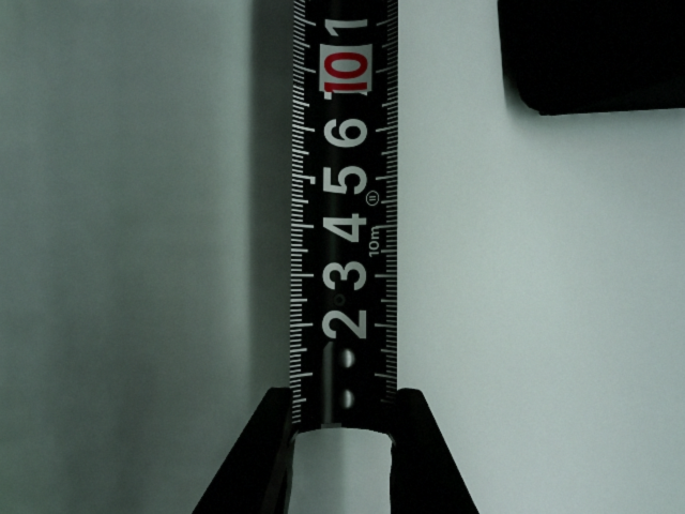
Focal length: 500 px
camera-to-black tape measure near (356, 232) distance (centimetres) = 10
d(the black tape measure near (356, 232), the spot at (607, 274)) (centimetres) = 9
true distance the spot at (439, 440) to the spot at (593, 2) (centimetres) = 12
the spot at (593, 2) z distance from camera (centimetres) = 13
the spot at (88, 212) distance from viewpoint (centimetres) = 15
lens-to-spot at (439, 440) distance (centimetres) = 8
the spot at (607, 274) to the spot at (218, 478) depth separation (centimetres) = 8
